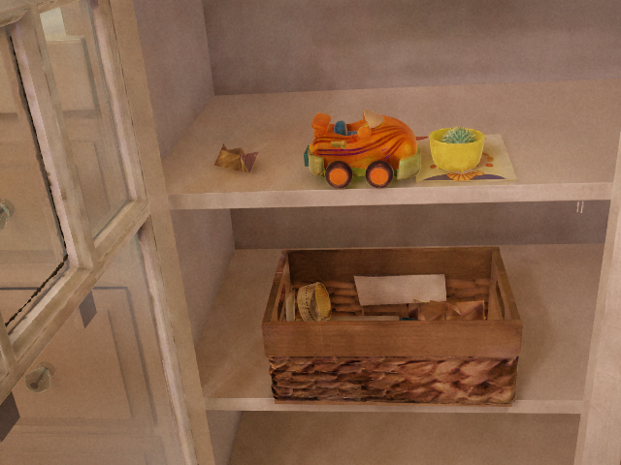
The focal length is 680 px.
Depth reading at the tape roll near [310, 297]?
around 90 cm
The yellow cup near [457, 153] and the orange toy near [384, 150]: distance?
around 8 cm
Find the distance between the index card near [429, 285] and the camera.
around 93 cm
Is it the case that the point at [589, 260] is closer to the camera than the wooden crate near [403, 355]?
nope
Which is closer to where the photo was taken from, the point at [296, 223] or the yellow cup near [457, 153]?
the yellow cup near [457, 153]
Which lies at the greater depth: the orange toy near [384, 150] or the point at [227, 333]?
the point at [227, 333]
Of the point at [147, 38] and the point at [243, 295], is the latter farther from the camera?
yep
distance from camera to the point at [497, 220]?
around 116 cm
